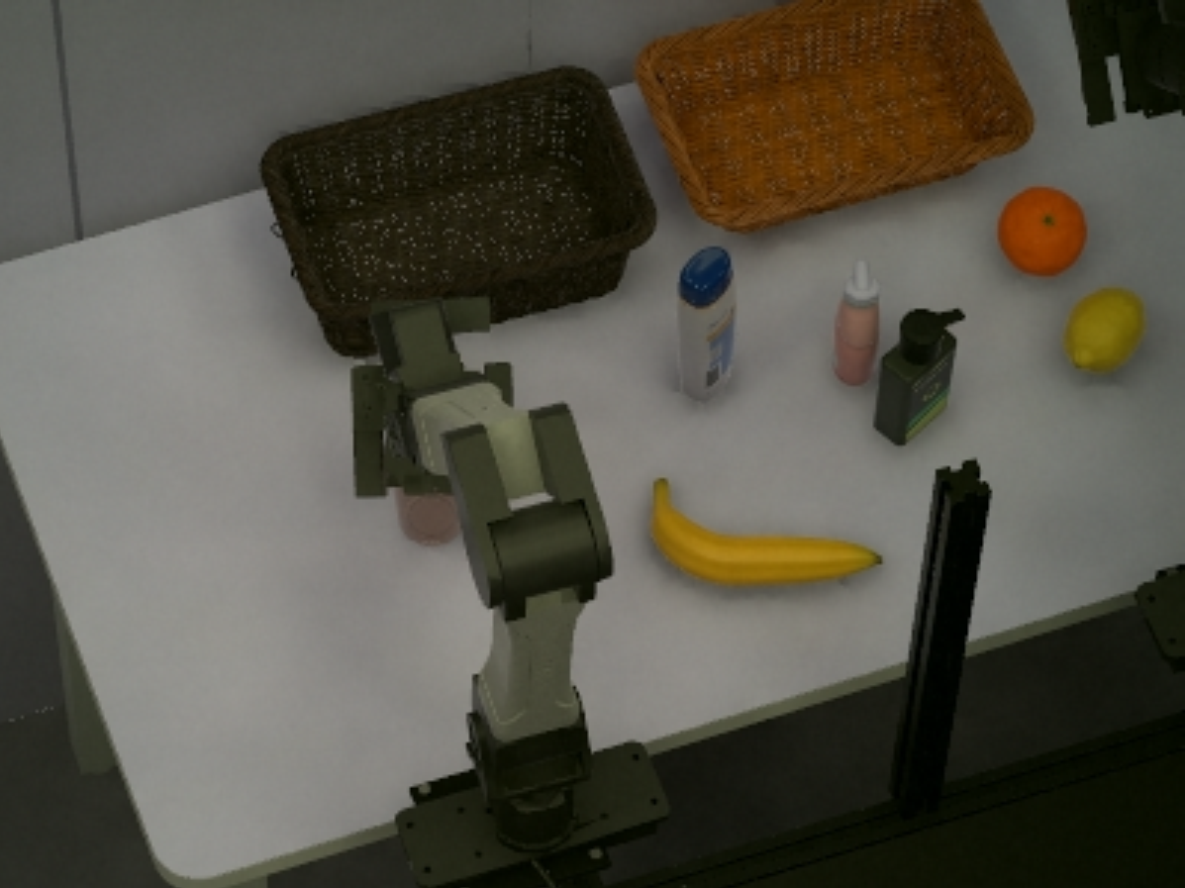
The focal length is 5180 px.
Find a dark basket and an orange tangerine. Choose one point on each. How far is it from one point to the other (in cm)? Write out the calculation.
Dark basket: at (610, 242), depth ≈ 413.4 cm
Orange tangerine: at (1058, 239), depth ≈ 419.1 cm
Difference in the image plane ≈ 36.5 cm
Depth difference = 419.1 − 413.4 = 5.7 cm
Total distance = √(difference in the image plane² + depth difference²) = √(36.5² + 5.7²) = 36.9 cm
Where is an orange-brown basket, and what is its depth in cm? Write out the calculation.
Position in the image: (818, 66)
Opposite edges: (665, 146), (1006, 53)
Apparent span = √((1006 − 665)² + (146 − 53)²) = 353 px
True span ≈ 29.8 cm
Distance = focal length × true span / apparent span = 5180 × 29.8 / 353 = 437.3 cm
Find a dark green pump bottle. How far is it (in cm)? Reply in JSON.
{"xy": [895, 399], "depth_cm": 409.5}
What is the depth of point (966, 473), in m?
3.584
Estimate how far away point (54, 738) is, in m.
4.851
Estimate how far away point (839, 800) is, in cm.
481.3
